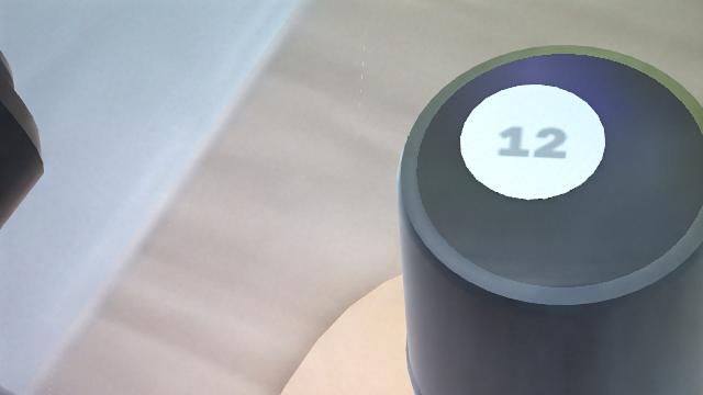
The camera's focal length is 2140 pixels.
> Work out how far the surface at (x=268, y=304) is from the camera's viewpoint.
22.8 inches
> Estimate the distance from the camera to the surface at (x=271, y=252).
23.1 inches
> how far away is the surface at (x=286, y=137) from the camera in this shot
24.1 inches
